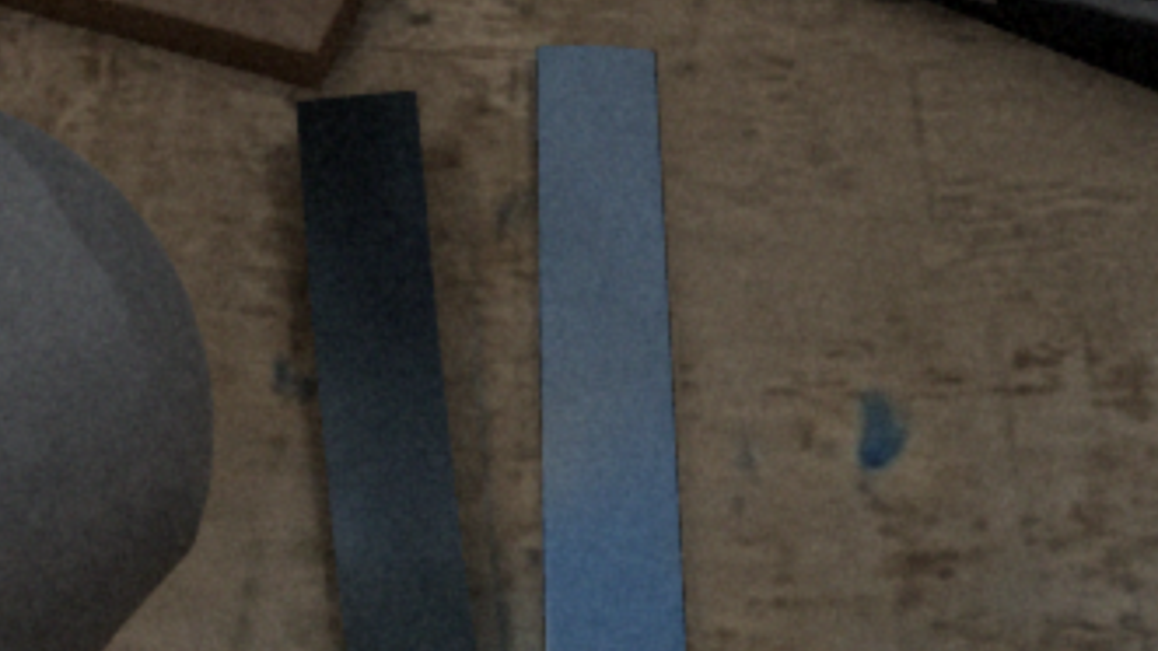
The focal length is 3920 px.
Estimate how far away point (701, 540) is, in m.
1.069
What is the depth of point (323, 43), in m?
1.171
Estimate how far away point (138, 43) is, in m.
1.193
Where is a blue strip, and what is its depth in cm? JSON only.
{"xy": [613, 323], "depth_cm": 111.5}
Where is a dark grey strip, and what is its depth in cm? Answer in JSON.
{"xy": [344, 201], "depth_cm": 111.8}
